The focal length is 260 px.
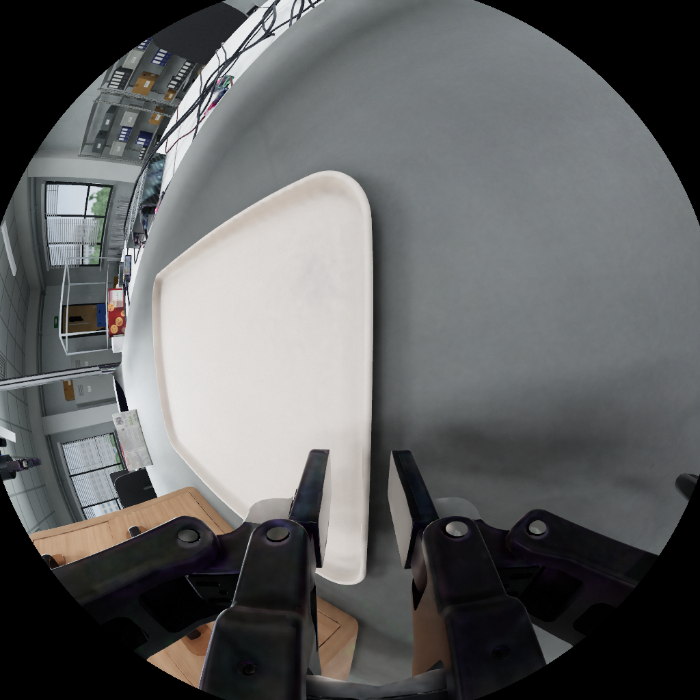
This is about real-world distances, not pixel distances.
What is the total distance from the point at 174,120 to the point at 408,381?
3.561ft

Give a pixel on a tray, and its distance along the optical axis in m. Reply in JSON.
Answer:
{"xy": [272, 393], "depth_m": 0.159}

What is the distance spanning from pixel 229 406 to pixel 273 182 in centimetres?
18.0

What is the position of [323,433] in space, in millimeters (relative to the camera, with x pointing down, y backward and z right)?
(46, -136, -15)

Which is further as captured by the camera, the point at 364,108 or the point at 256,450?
the point at 256,450

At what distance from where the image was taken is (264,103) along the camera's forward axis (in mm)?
153

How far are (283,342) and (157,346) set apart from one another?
0.307 m

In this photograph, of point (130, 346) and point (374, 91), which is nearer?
point (374, 91)

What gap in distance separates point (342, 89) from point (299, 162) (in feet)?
0.211

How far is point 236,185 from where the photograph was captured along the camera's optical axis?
0.176 meters

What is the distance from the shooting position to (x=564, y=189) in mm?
60

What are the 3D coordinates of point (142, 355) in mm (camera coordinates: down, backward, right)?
(14, -467, -491)

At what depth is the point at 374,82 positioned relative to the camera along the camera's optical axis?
0.094 meters

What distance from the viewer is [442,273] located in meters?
0.095

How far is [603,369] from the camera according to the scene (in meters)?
0.061

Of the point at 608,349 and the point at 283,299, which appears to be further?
the point at 283,299

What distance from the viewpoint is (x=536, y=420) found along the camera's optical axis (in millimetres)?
78

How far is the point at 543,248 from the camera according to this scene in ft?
0.231
